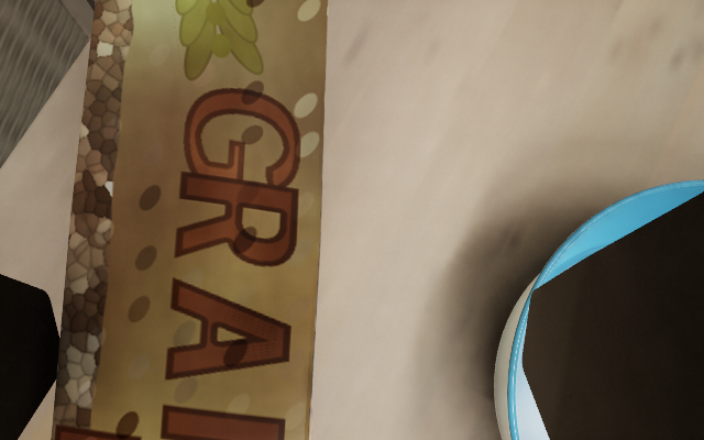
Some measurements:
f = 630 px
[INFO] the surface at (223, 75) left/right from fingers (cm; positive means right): -0.9
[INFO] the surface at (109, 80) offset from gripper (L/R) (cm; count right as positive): -2.5
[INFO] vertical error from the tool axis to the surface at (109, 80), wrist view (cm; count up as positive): +2.8
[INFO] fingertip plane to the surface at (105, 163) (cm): 0.9
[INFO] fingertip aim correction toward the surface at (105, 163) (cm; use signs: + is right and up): [-2.4, +1.9]
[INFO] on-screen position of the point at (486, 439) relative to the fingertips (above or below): below
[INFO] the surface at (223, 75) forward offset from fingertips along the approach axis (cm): 1.7
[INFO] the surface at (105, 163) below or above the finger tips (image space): above
